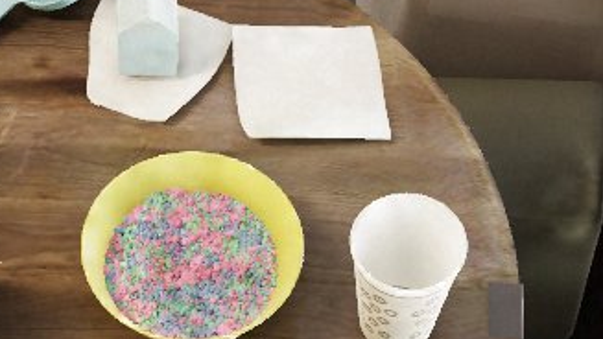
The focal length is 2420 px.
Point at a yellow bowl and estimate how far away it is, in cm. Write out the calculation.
Pixel: (159, 174)
Edge pixels: (119, 175), (265, 320)
Apparent span = sqrt((265 - 119)^2 + (320 - 175)^2) = 206 px
Physical span ≈ 16.7 cm
Distance from the camera = focal length * physical span / apparent span = 2420 * 16.7 / 206 = 196.2 cm
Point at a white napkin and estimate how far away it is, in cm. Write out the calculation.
Pixel: (312, 72)
Edge pixels: (234, 81), (381, 81)
Apparent span = 381 - 234 = 147 px
Physical span ≈ 12.6 cm
Distance from the camera = focal length * physical span / apparent span = 2420 * 12.6 / 147 = 207.4 cm
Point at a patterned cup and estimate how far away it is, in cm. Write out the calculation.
Pixel: (393, 253)
Edge pixels: (355, 272), (457, 272)
Apparent span = 457 - 355 = 102 px
Physical span ≈ 7.8 cm
Distance from the camera = focal length * physical span / apparent span = 2420 * 7.8 / 102 = 185.1 cm
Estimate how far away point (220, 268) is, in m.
1.932
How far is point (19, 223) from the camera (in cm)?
198.7
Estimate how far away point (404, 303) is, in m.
1.848
